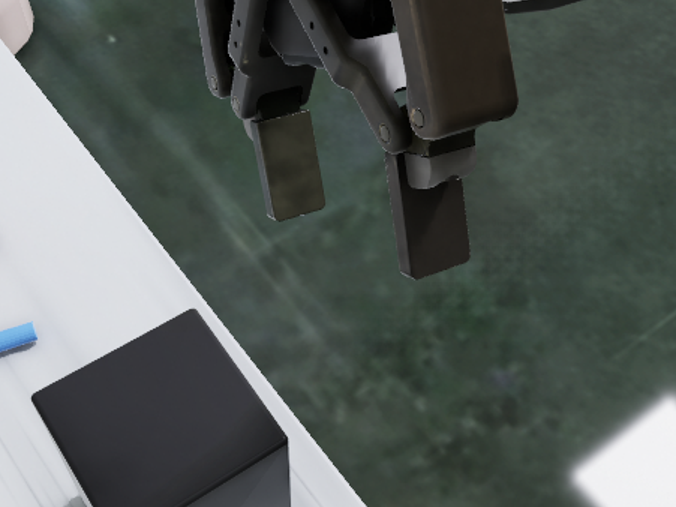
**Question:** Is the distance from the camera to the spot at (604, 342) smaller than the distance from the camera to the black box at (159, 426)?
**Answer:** No.

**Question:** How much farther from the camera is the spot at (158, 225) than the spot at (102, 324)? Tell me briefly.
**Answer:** Close to 24.6 in.

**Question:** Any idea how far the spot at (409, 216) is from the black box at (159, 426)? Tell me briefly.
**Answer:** Around 8.5 in.

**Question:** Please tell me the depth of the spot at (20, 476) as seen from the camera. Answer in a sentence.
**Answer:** That's 22.0 in.

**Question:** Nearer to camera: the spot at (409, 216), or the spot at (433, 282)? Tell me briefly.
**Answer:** The spot at (409, 216), I think.

